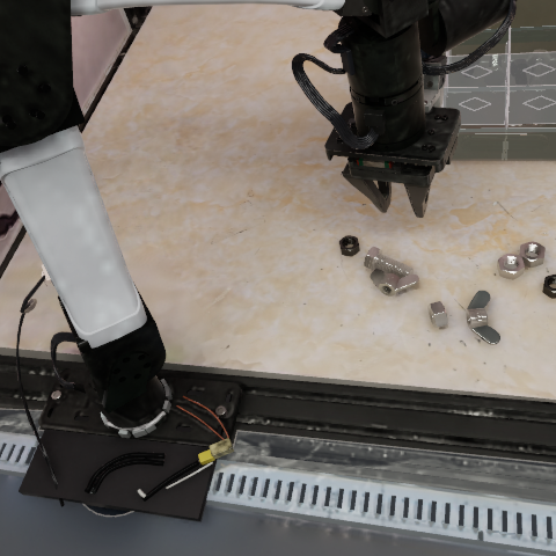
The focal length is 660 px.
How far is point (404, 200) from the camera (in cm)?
75.9
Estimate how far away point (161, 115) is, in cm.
95.6
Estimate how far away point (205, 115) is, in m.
0.934
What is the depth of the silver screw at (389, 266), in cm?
68.9
